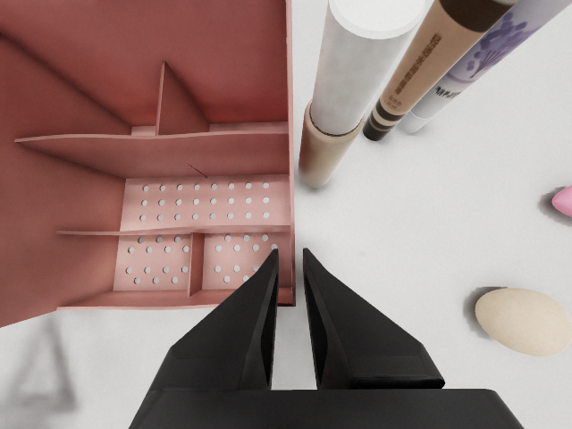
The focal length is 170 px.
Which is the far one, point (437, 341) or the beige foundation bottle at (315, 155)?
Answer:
point (437, 341)
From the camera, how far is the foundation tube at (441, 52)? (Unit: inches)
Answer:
3.6
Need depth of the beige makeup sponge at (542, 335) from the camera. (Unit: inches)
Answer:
4.2
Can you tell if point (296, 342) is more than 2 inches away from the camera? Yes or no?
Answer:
yes
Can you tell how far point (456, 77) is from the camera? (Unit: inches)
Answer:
4.4
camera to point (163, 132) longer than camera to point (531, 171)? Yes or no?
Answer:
no
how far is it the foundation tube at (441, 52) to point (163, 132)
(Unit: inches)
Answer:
6.4
